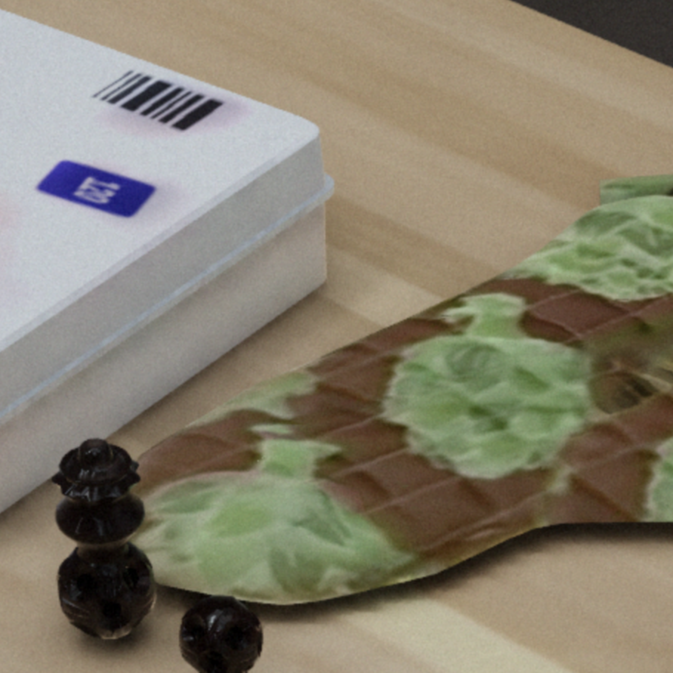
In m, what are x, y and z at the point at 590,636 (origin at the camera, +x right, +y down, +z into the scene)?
(0.079, 0.094, 1.450)

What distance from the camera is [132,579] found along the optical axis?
1.459 m

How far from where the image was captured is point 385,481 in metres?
1.499

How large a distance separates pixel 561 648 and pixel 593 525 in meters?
0.067

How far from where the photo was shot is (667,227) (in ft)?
5.295

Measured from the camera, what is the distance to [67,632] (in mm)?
1463

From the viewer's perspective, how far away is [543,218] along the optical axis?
166.2cm

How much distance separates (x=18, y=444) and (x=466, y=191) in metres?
0.242

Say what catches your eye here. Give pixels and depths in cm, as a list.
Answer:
- small black chess pawn (219,655): 139.5 cm

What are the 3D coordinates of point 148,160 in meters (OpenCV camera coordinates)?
(-0.064, -0.060, 1.583)

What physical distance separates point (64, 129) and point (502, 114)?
0.650ft

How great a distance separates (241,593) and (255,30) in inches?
15.06

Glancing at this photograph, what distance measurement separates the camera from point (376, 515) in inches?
58.46

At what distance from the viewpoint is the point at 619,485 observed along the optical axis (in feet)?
4.906

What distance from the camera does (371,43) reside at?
1775mm
